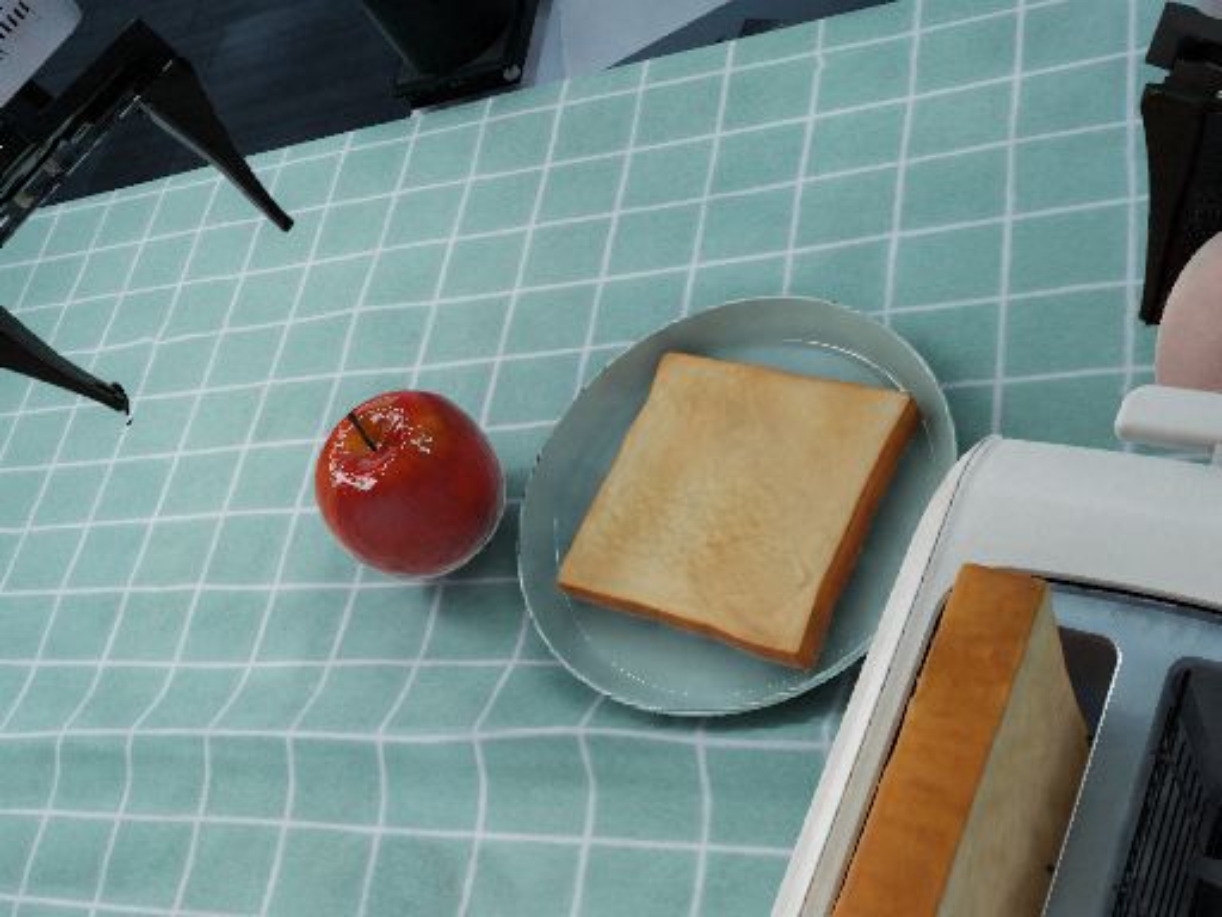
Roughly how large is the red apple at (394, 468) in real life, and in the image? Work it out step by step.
Physical size ≈ 7.8 cm
Opposite edges: (343, 417), (477, 551)
Apparent size = √((477 - 343)² + (551 - 417)²) = 190 px
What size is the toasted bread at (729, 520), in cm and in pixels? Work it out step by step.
Physical size ≈ 11.1 cm
Opposite edges: (682, 630), (793, 375)
Apparent size = √((793 - 682)² + (630 - 375)²) = 278 px
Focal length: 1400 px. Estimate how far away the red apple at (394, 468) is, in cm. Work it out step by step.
Distance from the camera = focal length × physical size / apparent size = 1400 × 7.8 / 190 = 57.5 cm
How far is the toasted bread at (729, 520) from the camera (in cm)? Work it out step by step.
Distance from the camera = focal length × physical size / apparent size = 1400 × 11.1 / 278 = 55.9 cm
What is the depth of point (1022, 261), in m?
0.56
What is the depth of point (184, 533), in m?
0.70
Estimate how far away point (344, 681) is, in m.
0.60
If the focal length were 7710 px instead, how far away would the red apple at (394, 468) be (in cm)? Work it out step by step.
Distance from the camera = focal length × physical size / apparent size = 7710 × 7.8 / 190 = 316.5 cm
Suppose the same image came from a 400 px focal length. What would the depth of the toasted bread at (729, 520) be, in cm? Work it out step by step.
Distance from the camera = focal length × physical size / apparent size = 400 × 11.1 / 278 = 16.0 cm
